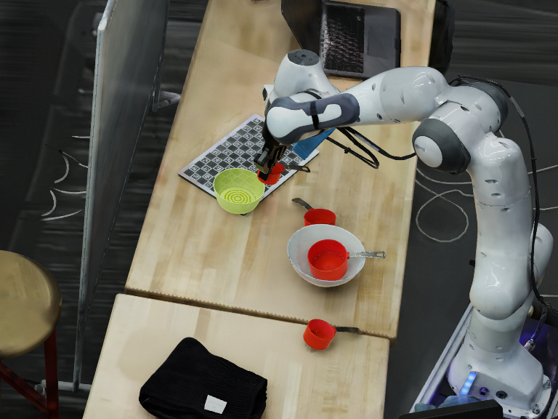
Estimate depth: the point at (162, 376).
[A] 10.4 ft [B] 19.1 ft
[A] 10.4 ft
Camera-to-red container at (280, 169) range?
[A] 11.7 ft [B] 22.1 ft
[A] 11.7 ft
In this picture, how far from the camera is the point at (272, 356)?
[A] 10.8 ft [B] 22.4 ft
[A] 10.8 ft
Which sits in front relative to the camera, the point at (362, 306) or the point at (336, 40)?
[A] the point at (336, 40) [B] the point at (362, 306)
[B] the point at (362, 306)
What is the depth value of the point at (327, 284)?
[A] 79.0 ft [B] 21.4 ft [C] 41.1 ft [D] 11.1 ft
[D] 11.1 ft
